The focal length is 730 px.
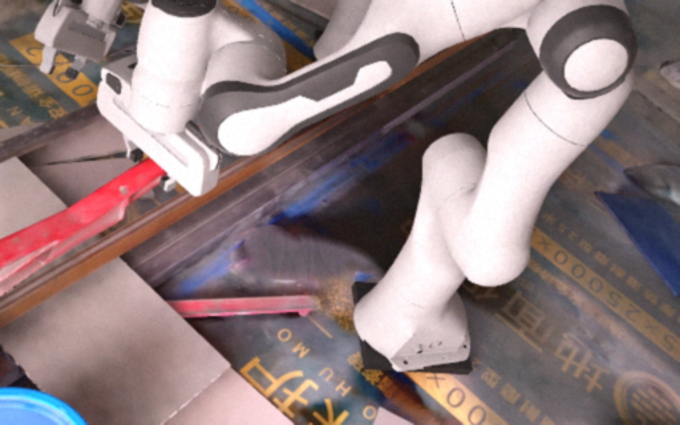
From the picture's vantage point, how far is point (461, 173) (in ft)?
3.455

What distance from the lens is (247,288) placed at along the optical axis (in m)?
1.283

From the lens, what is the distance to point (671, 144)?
81.84 inches

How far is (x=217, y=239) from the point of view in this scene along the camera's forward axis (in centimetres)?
130.3

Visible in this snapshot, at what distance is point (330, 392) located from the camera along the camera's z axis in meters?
1.204

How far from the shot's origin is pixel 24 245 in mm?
895

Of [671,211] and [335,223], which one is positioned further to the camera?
[671,211]

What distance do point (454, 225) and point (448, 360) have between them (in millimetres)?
365

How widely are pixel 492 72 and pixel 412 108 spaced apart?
1.339 ft

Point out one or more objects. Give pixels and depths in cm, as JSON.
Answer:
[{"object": "flat dark-blue board", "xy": [659, 253], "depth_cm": 171.8}, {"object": "long tile", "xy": [126, 368], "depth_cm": 106.2}]

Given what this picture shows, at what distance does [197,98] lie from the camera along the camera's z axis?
2.952ft

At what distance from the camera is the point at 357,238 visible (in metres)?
1.449

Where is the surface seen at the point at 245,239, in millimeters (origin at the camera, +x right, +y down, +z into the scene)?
(-177, 51, 1354)

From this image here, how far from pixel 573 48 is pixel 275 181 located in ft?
2.491

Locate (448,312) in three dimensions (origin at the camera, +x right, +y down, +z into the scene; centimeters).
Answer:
(18.4, 17.1, 124.0)

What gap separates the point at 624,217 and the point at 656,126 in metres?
0.493

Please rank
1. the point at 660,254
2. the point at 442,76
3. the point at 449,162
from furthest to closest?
the point at 442,76 → the point at 660,254 → the point at 449,162

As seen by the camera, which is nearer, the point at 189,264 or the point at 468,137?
the point at 468,137
